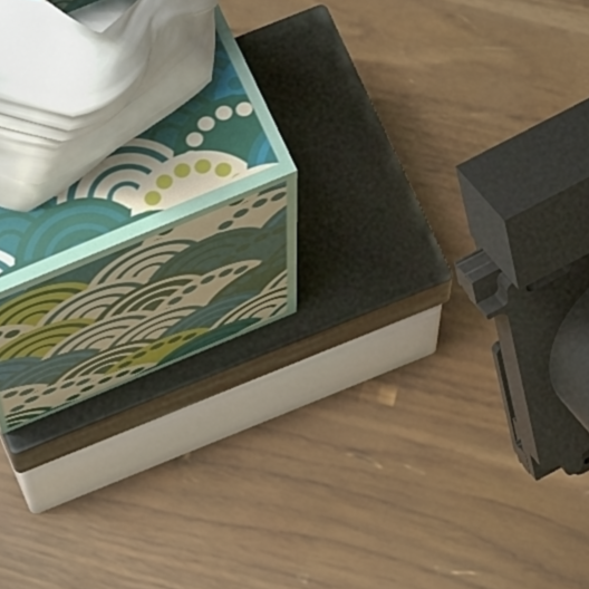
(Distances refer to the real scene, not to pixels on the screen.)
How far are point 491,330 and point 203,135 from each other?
0.236 metres

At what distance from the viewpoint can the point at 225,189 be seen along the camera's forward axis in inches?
38.84

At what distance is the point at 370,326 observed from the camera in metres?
1.126

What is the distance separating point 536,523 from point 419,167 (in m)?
0.144

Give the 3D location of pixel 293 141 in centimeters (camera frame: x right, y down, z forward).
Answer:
(0.0, -5.4, 113.2)

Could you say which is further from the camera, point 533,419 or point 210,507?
point 210,507

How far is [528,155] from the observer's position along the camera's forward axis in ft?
2.696

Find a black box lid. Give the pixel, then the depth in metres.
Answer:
(350, 199), 1.125 metres

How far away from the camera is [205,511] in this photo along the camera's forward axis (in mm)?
1172

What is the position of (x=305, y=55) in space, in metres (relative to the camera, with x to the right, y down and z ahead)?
(0.004, -0.084, 1.144)

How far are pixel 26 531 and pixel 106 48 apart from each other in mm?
308

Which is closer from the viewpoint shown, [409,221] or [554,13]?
[409,221]

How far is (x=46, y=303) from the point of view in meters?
0.996

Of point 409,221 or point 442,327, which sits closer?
point 409,221

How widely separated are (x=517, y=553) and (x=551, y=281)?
0.306 meters

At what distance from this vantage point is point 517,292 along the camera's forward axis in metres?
0.873

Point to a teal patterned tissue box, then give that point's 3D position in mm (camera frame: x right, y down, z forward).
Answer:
(148, 245), at (-45, -15, 991)

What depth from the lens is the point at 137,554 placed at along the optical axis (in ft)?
3.826

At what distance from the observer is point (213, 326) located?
42.66 inches
